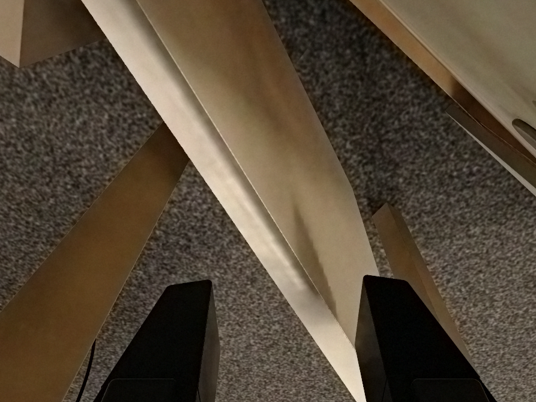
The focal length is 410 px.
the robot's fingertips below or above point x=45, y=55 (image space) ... below
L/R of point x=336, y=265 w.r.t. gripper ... right
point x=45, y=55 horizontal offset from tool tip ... 121 mm to the left
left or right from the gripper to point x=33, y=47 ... left
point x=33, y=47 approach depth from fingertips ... 127 mm
